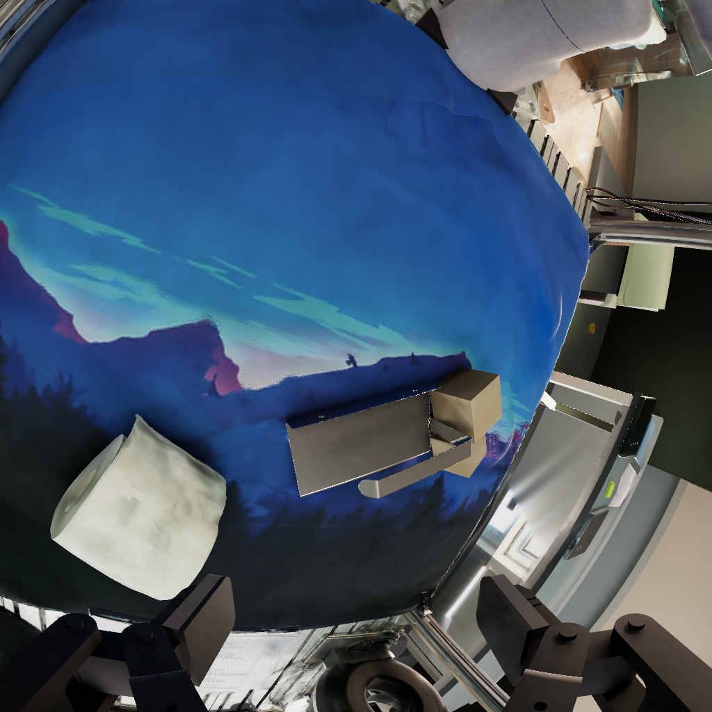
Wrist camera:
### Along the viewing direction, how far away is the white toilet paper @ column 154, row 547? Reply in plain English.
Roughly 8.0 inches from the viewpoint.

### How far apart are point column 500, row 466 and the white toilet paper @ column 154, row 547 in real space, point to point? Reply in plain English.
Just about 19.8 inches.

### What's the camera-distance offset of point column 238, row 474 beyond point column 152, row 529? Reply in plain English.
Looks like 4.3 inches.

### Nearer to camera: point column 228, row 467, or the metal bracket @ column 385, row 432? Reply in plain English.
point column 228, row 467

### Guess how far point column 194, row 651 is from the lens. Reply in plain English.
Maybe 2.4 inches.

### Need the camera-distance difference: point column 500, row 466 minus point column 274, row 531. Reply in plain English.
It's 6.7 inches farther away.

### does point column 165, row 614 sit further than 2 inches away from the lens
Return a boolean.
true

